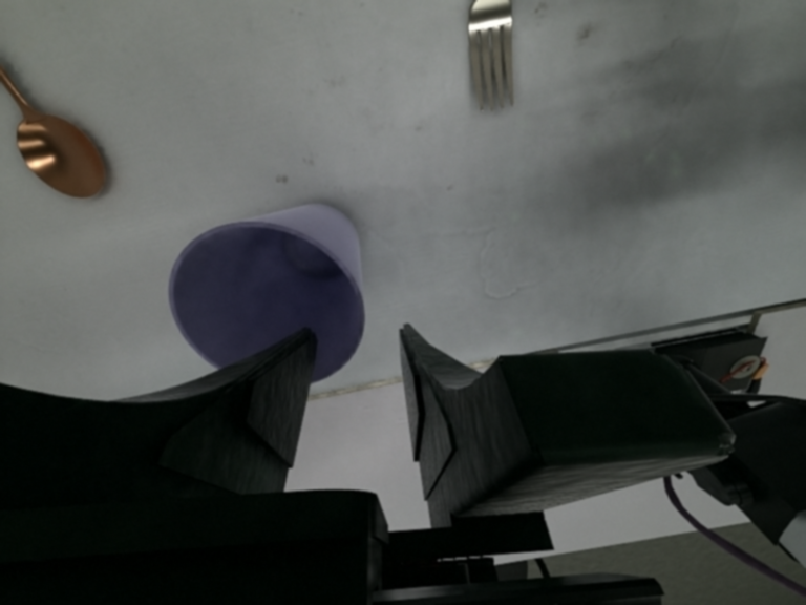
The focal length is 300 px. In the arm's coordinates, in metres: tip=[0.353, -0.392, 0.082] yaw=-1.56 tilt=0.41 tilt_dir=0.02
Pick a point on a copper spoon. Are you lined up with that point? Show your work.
Copper spoon: pixel (61, 142)
Where the gripper would land: (358, 296)
Error right in the picture ≈ -0.203 m
Error up in the picture ≈ 0.078 m
Picture right, in the arm's axes = (cos(yaw), sin(yaw)) = (cos(-1.56), sin(-1.56)) = (0.011, -1.000)
Picture up, in the arm's axes = (-sin(yaw), cos(yaw)) = (1.000, 0.011)
Move = error right · picture right + error up · picture up = -0.203 · (0.011, -1.000) + 0.078 · (1.000, 0.011) = (0.076, 0.204) m
New position = tip + move = (0.353, -0.392) + (0.076, 0.204) = (0.429, -0.188) m
Length of the move = √(0.076² + 0.204²) = 0.218 m
Lined up (within 0.02 m)? 0.218 ≥ 0.02, so no
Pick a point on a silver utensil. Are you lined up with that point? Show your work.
Silver utensil: pixel (500, 17)
Where the gripper would land: (358, 296)
Error right in the picture ≈ 0.092 m
Error up in the picture ≈ 0.143 m
Picture right, in the arm's axes = (cos(yaw), sin(yaw)) = (cos(-1.56), sin(-1.56)) = (0.011, -1.000)
Picture up, in the arm's axes = (-sin(yaw), cos(yaw)) = (1.000, 0.011)
Move = error right · picture right + error up · picture up = 0.092 · (0.011, -1.000) + 0.143 · (1.000, 0.011) = (0.144, -0.090) m
New position = tip + move = (0.353, -0.392) + (0.144, -0.090) = (0.497, -0.482) m
Length of the move = √(0.144² + (-0.090)²) = 0.170 m
Lined up (within 0.02 m)? 0.170 ≥ 0.02, so no
